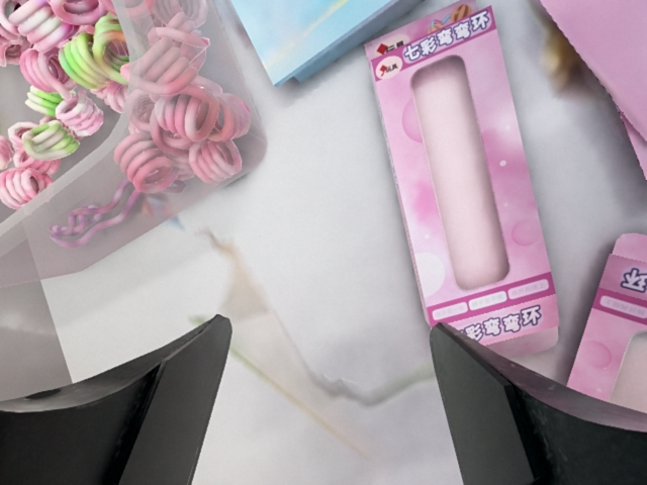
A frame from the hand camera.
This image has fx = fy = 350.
Input: Depth estimate for the empty pink window box at (471, 106), please. No need to be exact.
Output: roughly 0.22 metres
Input: At what distance from the camera does point (333, 231) appear? No need to be exact.
Output: roughly 0.28 metres
Input: Point (123, 450) and point (301, 37): which one is nearer to the camera?
Output: point (123, 450)
Input: What distance is there between point (615, 294) and the empty pink window box at (471, 106)? No need to be exact.
Output: roughly 0.14 metres
Input: Which is the more faraway one, point (151, 276) or point (644, 83)?
Output: point (151, 276)
Input: How far off is point (333, 231) from point (151, 276)? No need to be exact.
Output: roughly 0.20 metres
